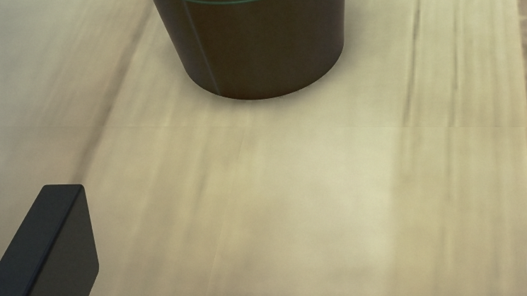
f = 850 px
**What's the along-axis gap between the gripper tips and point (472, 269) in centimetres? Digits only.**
3.7

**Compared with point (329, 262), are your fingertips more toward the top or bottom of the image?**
top

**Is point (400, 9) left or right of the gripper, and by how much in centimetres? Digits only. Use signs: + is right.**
2.4

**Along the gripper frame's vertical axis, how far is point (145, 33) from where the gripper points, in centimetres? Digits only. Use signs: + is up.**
-3.0

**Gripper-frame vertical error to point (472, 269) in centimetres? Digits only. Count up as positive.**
-5.3

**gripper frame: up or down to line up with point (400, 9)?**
down

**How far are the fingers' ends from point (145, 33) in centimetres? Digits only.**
16.8

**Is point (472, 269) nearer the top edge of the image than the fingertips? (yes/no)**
no

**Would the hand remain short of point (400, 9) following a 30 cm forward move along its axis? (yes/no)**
no

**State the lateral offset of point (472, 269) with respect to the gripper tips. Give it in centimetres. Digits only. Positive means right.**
4.0

